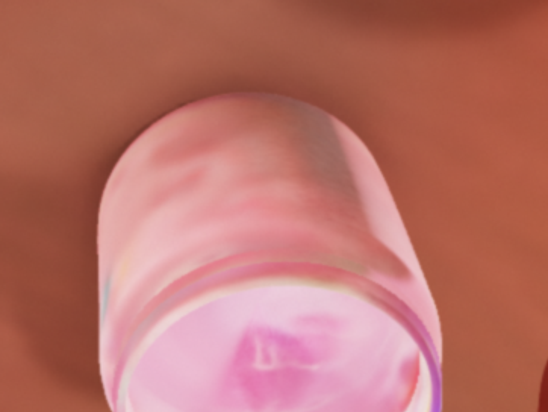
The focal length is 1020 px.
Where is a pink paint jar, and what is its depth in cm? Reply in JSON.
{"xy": [312, 368], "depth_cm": 29.9}
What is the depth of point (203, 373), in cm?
30.1
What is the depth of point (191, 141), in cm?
28.4
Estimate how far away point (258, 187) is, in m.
0.25
